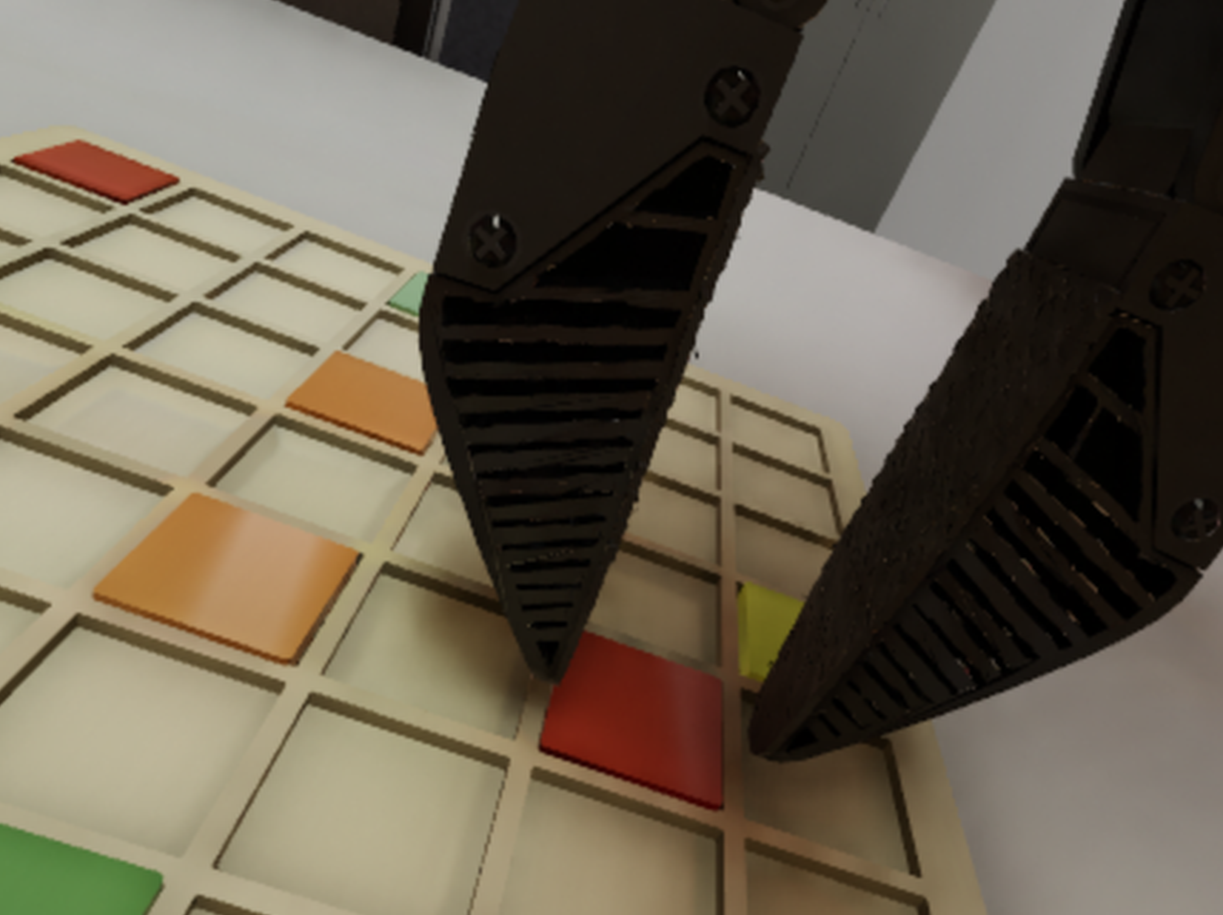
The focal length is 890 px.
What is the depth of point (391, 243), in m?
0.251
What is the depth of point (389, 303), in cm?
20.9
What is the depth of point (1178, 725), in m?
0.187
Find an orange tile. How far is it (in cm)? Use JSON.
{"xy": [232, 554], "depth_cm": 12.2}
